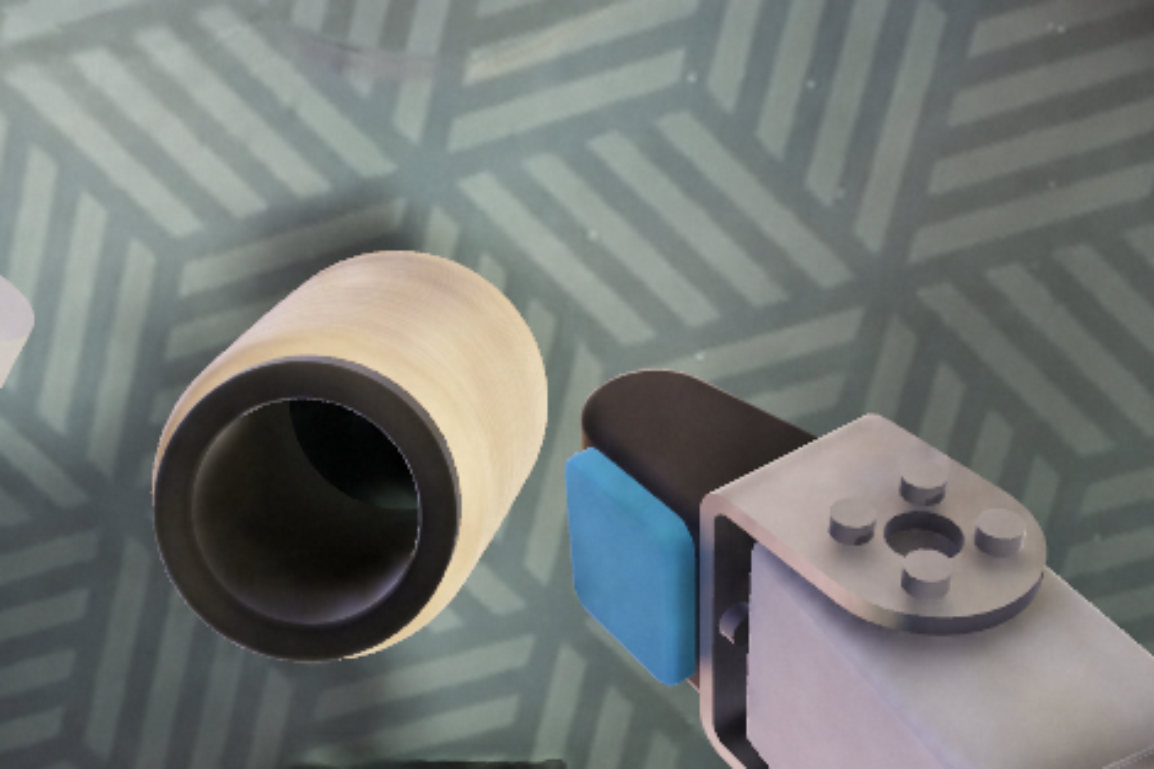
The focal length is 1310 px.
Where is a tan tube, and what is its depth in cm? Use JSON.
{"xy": [288, 585], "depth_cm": 15.1}
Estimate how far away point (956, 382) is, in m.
0.232
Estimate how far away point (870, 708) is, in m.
0.104
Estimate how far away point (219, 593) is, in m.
0.133
